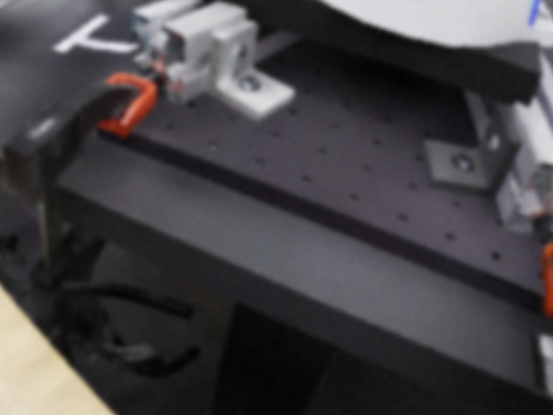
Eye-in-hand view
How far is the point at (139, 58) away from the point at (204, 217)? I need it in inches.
4.4 inches.
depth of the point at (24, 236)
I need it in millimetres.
1198 millimetres.
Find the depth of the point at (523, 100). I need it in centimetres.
29.1 centimetres.
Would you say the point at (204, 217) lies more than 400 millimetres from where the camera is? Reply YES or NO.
NO.
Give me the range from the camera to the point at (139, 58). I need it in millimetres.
323 millimetres.
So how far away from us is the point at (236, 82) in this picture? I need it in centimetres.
33.0 centimetres.
